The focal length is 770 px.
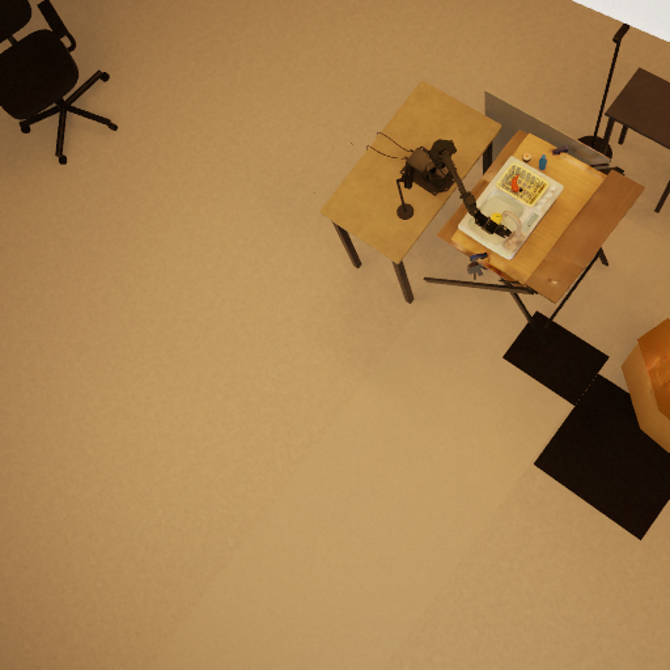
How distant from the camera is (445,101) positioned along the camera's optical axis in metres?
3.502

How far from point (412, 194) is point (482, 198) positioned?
331mm

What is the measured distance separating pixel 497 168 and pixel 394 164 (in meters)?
0.457

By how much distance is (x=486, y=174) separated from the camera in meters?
3.360

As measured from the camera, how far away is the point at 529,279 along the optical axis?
310.9 centimetres

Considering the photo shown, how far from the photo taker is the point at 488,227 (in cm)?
308.5

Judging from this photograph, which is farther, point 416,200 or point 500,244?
point 416,200

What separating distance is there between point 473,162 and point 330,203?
2.149ft

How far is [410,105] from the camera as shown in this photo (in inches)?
139.02

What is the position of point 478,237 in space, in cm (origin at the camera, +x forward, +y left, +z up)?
(319.2, -59.3, 40.3)

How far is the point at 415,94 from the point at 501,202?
2.261ft

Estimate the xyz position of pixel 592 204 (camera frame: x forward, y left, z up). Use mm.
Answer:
(3139, -1046, 530)

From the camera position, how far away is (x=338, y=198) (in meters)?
3.479

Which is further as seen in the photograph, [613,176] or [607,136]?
[607,136]

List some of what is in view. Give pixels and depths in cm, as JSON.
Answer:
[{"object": "yellow dish rack", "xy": [541, 189], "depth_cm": 322.9}]

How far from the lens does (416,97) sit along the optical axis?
353.5 cm

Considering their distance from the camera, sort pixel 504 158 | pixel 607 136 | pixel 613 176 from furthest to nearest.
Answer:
pixel 607 136 → pixel 504 158 → pixel 613 176

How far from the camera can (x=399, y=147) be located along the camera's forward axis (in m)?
3.486
